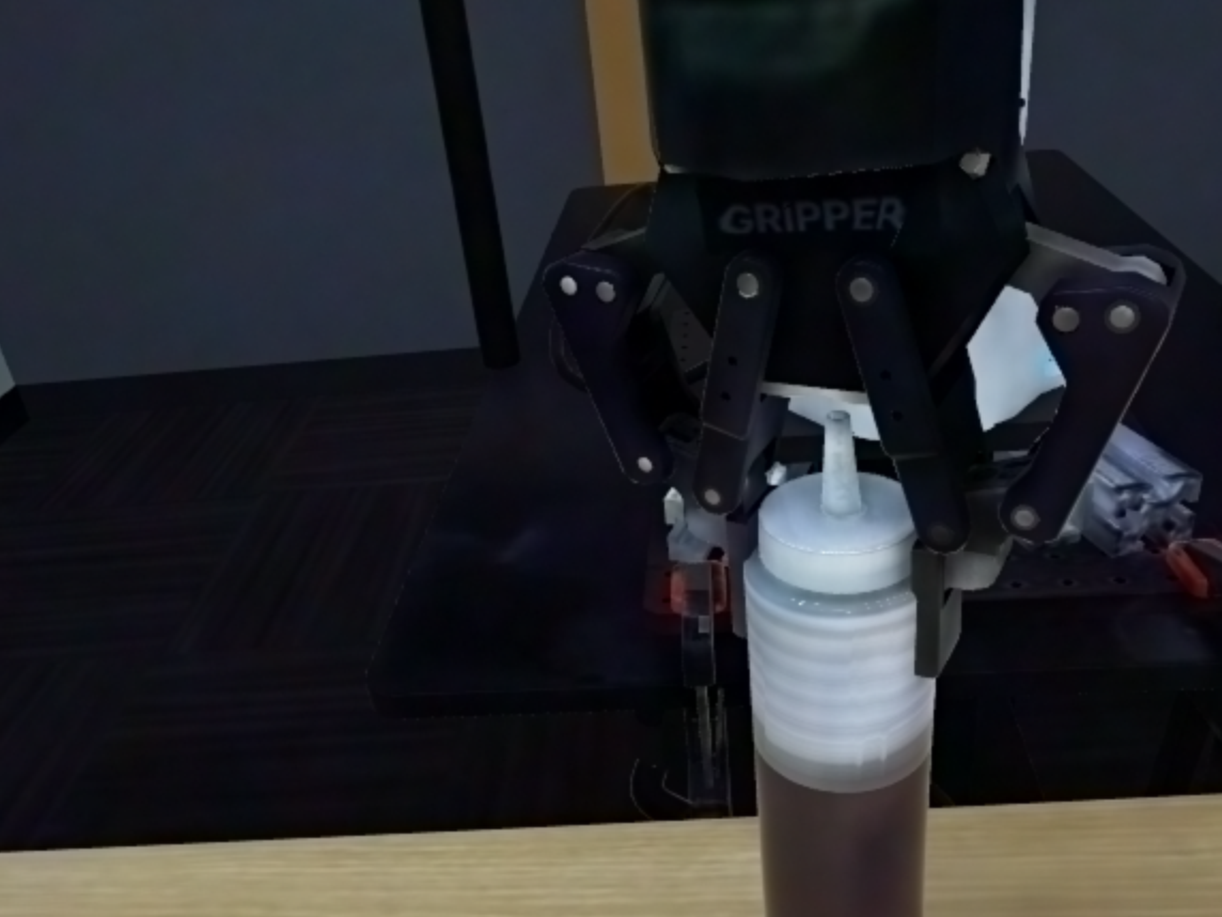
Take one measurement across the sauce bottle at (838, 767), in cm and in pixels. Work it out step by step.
Real size ≈ 4.6 cm
Endpoints: (756, 772), (931, 762)
Size in pixels = √((931 - 756)² + (772 - 762)²) = 175 px
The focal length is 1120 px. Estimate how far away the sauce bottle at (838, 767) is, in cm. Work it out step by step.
Depth = focal length · real size / size in pixels = 1120 · 4.6 / 175 = 29.4 cm
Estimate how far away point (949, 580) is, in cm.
25.8
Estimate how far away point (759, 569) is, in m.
0.275
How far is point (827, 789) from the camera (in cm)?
28.8
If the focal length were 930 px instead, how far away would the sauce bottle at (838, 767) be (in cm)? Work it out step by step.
Depth = focal length · real size / size in pixels = 930 · 4.6 / 175 = 24.4 cm
